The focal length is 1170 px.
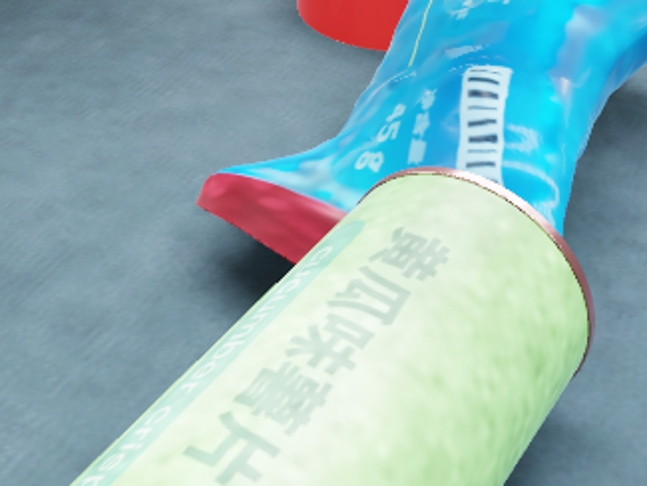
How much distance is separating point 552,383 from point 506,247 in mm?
31

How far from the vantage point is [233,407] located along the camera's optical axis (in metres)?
0.211

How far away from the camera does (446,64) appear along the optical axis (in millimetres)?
345

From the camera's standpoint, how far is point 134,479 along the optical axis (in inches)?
7.90

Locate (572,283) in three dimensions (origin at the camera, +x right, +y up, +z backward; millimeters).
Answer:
(55, -9, -259)

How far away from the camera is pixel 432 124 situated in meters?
0.334

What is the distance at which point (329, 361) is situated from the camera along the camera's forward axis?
21.9cm

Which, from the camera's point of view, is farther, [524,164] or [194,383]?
[524,164]

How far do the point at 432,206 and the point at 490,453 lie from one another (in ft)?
0.181

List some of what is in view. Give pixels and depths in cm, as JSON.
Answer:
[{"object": "blue snack bag", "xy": [474, 46], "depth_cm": 34.2}, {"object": "green cylindrical can", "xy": [444, 369], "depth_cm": 22.7}]

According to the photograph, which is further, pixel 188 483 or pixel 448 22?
pixel 448 22

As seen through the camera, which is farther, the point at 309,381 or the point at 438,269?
the point at 438,269

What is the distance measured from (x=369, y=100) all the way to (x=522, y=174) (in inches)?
2.90

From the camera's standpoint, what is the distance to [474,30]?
0.346m

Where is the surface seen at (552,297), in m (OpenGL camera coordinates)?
(0.049, -0.012, -0.253)

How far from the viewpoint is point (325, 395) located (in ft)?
0.701

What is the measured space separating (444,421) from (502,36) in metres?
0.153

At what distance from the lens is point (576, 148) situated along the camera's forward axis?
31.9 centimetres
